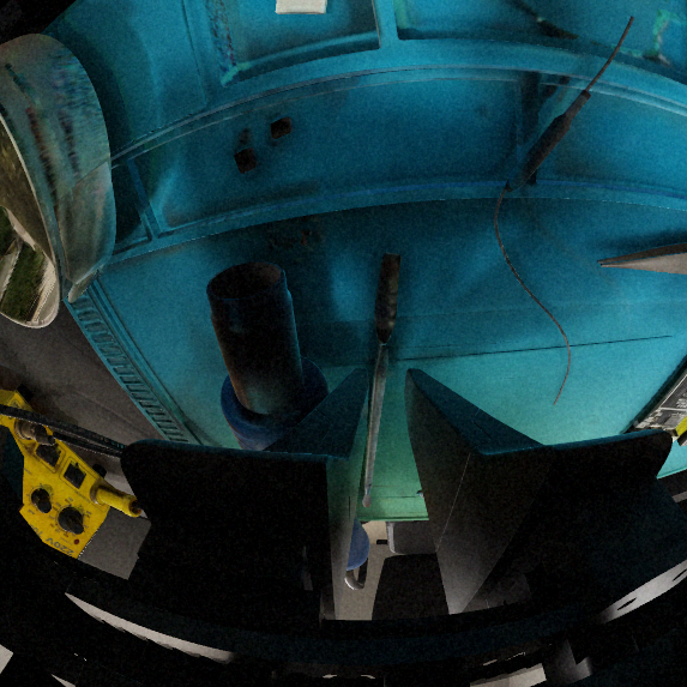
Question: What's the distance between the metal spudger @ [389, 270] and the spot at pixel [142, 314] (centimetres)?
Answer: 9.4

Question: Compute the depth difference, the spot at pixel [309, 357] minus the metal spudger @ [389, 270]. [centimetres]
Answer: 3.1

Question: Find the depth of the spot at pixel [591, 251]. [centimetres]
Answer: 7.8

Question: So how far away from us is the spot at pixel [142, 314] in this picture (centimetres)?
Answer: 11.3

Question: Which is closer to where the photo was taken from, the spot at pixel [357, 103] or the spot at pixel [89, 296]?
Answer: spot at pixel [357, 103]

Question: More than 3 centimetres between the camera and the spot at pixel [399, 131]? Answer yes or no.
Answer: Yes.

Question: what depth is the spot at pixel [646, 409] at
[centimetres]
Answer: 11.7

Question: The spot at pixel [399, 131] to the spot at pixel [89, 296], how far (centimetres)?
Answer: 12.7

